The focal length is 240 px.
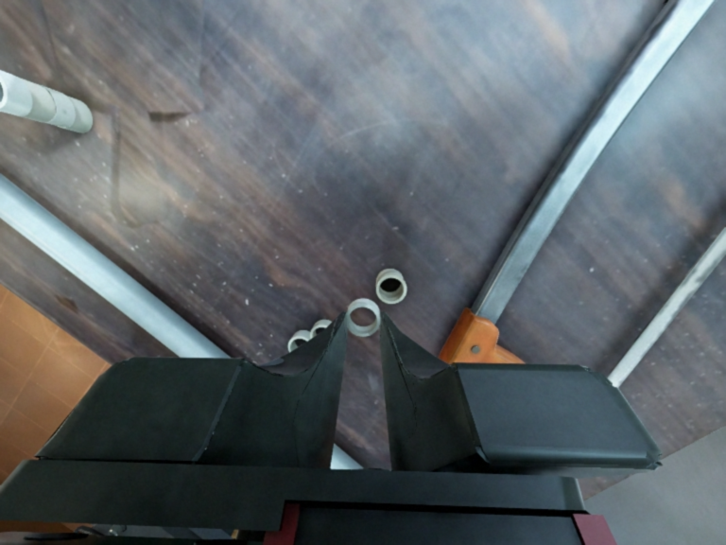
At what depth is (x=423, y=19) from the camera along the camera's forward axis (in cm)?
14.2

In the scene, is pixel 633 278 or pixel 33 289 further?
pixel 33 289

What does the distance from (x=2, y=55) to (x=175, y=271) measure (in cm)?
17.9

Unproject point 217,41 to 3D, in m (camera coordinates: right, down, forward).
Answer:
(-0.093, -0.149, 0.152)

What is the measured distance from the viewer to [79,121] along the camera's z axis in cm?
16.3

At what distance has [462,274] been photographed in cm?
17.9

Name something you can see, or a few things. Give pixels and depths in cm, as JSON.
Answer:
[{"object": "long white plastic pipe", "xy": [173, 333], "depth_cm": 18.7}, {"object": "orange handled hacksaw", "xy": [627, 88], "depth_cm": 13.2}, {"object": "pipe ring", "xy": [365, 303], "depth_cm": 13.9}]

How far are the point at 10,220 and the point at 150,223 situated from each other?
8.7cm

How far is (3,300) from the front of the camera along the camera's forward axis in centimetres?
109.4

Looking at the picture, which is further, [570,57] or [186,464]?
[570,57]

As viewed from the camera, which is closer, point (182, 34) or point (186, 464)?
point (186, 464)

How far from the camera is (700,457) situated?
0.399 metres

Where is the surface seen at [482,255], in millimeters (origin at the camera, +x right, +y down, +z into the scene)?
(88, -12, 174)

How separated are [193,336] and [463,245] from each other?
0.225m

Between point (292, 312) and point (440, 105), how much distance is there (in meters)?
0.183

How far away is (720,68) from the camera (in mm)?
138

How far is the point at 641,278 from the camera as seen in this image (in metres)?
0.170

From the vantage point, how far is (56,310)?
0.213 m
